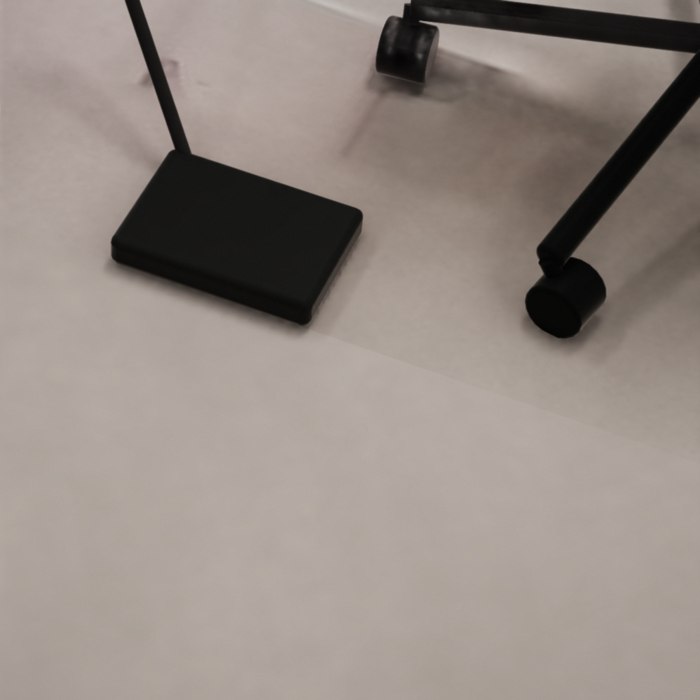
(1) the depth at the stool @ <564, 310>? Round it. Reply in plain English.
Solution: Approximately 232 cm.
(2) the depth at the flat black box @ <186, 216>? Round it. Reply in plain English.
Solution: Approximately 238 cm.
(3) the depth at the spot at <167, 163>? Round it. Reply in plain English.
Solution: Approximately 243 cm.
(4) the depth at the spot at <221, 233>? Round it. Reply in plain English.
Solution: Approximately 237 cm.
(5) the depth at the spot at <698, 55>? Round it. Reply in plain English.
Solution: Approximately 245 cm.
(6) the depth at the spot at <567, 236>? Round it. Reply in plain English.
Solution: Approximately 232 cm.
